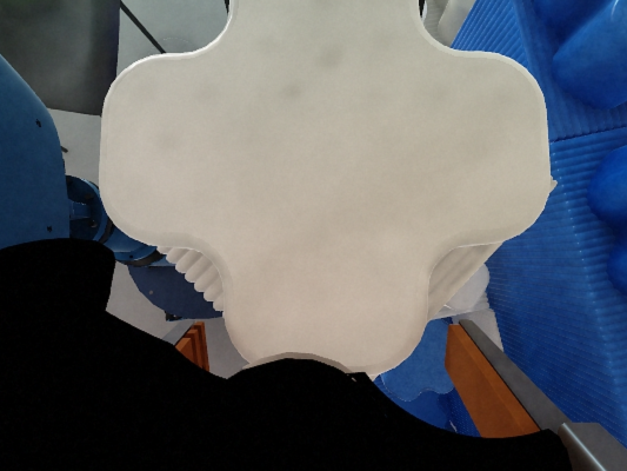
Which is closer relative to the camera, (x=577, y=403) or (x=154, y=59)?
(x=154, y=59)

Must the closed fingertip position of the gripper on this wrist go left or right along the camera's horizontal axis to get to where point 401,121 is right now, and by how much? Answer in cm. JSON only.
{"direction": "right", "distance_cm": 2.2}

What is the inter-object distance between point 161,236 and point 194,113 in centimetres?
3.7

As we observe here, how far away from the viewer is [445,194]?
84mm

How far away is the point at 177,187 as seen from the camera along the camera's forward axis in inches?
3.53

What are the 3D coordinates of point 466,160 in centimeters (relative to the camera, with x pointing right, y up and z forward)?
(4.4, 2.2, 8.4)

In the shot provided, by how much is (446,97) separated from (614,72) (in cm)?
19.0

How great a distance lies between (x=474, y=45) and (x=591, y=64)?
0.120 meters

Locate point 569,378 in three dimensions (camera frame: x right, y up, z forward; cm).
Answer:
(21.7, -12.1, 24.0)

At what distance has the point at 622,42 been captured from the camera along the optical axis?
0.164 meters

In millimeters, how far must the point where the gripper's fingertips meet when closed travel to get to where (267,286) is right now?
24

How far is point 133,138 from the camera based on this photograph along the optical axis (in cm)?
9.2

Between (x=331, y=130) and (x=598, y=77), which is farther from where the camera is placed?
(x=598, y=77)

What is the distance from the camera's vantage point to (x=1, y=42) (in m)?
0.937

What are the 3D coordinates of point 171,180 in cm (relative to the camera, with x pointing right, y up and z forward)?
(-4.1, 1.6, 9.0)

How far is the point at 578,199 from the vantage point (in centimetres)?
20.5

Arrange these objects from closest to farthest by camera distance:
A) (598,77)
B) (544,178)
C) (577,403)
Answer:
1. (544,178)
2. (598,77)
3. (577,403)

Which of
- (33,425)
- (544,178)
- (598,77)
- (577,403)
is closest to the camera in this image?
(33,425)

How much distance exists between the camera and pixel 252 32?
92mm

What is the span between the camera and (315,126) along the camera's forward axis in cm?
8.8

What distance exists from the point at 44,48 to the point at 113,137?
3.939 ft

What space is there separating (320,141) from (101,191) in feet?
0.212

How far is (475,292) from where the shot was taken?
30.0 cm

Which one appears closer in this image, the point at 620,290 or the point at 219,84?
the point at 219,84

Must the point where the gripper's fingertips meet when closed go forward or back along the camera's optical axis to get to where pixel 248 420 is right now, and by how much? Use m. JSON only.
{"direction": "back", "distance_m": 0.072}

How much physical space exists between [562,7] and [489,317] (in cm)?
30.7

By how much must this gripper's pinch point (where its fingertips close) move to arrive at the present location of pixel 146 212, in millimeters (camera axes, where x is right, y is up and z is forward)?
(-51, 38, 2)
